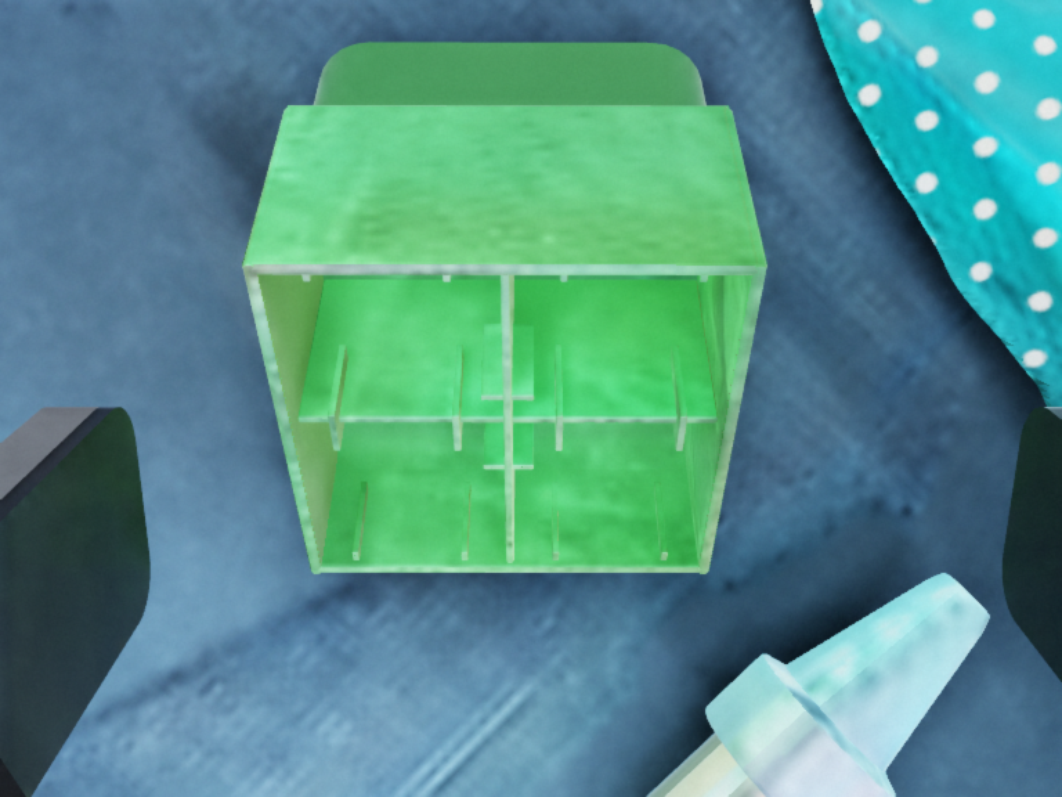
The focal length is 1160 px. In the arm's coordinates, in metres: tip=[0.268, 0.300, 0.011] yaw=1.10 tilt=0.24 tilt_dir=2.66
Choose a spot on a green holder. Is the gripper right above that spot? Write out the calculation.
Green holder: pixel (457, 332)
Where the gripper would land: (557, 400)
Error right in the picture ≈ -0.015 m
Error up in the picture ≈ 0.012 m
Picture right, in the arm's axes = (cos(yaw), sin(yaw)) = (cos(1.10), sin(1.10)) = (0.454, 0.891)
Picture up, in the arm's axes = (-sin(yaw), cos(yaw)) = (-0.891, 0.454)
Move = error right * picture right + error up * picture up = -0.015 * (0.454, 0.891) + 0.012 * (-0.891, 0.454) = (-0.018, -0.008) m
New position = tip + move = (0.268, 0.300) + (-0.018, -0.008) = (0.250, 0.292) m
Length of the move = sqrt((-0.018)^2 + (-0.008)^2) = 0.01970 m
Lined up (within 0.02 m)? 0.01970 < 0.02, so yes
